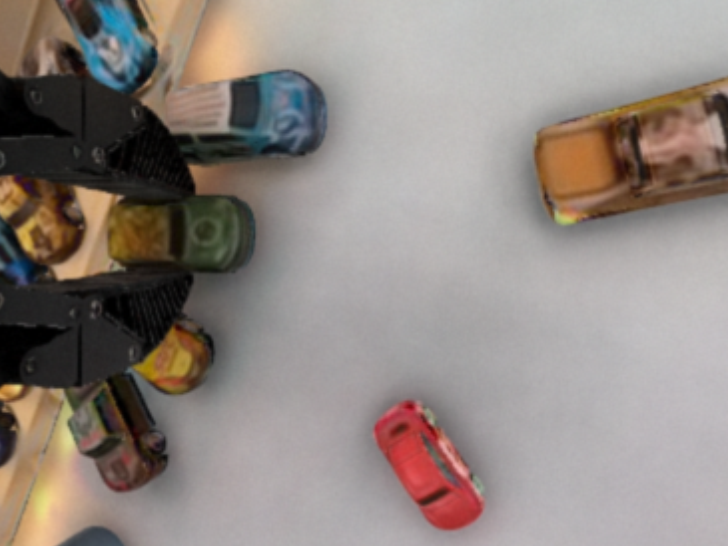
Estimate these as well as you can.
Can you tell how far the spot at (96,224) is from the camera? 20 cm
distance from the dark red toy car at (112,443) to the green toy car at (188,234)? 10 cm
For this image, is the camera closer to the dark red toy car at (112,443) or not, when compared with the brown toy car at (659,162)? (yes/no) no
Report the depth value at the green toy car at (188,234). 18 cm
